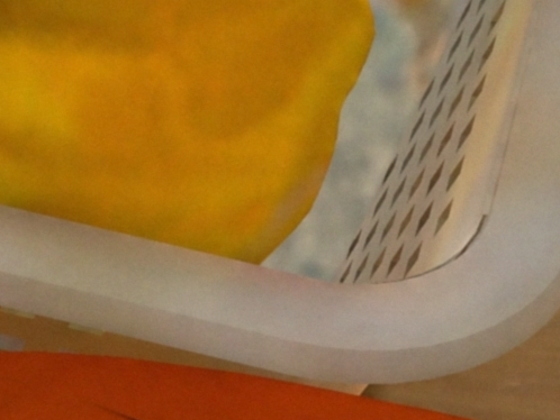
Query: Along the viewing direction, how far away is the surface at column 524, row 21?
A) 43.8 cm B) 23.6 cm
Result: A
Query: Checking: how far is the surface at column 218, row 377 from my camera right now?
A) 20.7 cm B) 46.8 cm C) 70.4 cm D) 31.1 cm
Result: D
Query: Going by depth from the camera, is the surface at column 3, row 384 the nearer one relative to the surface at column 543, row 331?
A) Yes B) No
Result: A
